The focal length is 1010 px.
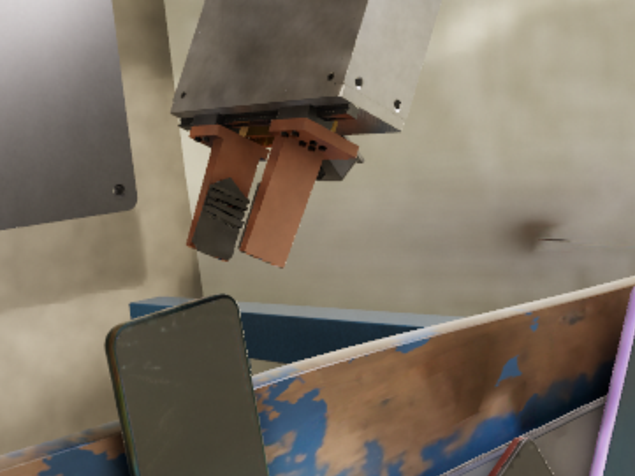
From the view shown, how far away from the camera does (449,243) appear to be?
109.7cm

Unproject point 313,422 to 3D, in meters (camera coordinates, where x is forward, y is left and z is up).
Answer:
(0.567, 0.002, -0.104)

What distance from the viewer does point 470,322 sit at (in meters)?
0.669

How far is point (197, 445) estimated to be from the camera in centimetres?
50.1

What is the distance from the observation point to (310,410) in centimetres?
56.6

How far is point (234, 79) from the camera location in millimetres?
533

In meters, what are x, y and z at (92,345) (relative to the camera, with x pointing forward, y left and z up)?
(1.323, 0.301, -0.144)

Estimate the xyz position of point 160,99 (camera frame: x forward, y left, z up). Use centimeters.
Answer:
(140.1, 21.8, 19.4)

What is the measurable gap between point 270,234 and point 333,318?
1.881 feet

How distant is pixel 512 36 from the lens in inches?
39.40

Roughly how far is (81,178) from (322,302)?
1.485ft

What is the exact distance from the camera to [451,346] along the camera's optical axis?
64.5 centimetres

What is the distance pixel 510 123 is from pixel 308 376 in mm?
524

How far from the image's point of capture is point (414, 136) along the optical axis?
1107 mm

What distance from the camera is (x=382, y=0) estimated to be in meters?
0.479
